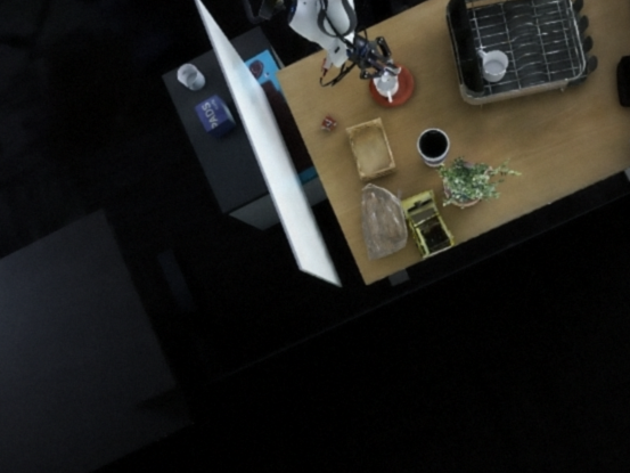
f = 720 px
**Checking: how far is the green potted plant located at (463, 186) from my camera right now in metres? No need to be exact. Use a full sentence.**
The green potted plant located at (463, 186) sits 2.0 meters from the camera.

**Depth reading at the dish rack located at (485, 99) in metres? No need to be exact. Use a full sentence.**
Relative to the camera, the dish rack located at (485, 99) sits at a depth of 2.0 meters.

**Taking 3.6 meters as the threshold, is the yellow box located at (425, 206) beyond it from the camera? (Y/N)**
N

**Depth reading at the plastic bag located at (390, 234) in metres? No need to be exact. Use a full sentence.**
The camera sees the plastic bag located at (390, 234) at a depth of 2.1 meters.

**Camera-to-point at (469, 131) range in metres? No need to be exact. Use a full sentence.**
The point at (469, 131) is at a depth of 2.1 meters.

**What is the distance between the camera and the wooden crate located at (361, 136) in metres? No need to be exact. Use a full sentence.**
The picture puts the wooden crate located at (361, 136) at a depth of 2.2 meters.

